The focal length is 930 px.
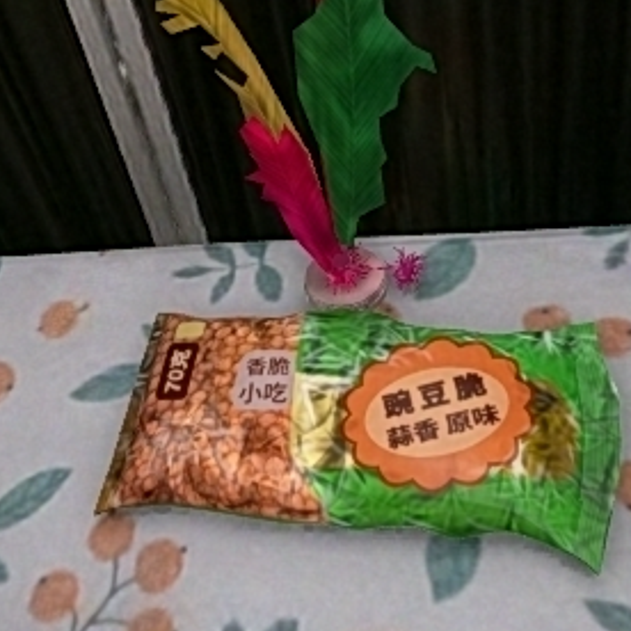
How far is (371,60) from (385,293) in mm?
144

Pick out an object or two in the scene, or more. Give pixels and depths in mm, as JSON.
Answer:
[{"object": "colourful feathered ornament", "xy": [369, 67], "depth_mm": 347}]

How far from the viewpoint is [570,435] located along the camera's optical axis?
0.386 metres

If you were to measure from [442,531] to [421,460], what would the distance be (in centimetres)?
2.7

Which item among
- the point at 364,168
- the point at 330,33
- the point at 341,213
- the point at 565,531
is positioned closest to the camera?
the point at 330,33

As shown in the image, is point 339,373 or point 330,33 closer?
point 330,33

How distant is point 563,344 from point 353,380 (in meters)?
0.091

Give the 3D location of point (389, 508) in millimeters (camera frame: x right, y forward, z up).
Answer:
(28, 375, -73)

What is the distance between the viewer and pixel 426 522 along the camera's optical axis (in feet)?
1.228

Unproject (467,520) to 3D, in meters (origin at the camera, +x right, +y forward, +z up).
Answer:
(0.056, 0.371, -0.076)

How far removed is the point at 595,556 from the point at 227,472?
0.460 ft

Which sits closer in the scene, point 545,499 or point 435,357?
point 545,499

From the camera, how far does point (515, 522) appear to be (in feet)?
1.211

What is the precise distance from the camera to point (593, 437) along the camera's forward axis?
38.8 centimetres

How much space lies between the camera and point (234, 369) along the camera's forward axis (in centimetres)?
41.4

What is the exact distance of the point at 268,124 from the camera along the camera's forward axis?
0.394 meters

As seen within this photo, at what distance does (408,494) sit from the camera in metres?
0.374

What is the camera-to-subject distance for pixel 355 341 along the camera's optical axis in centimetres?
41.2
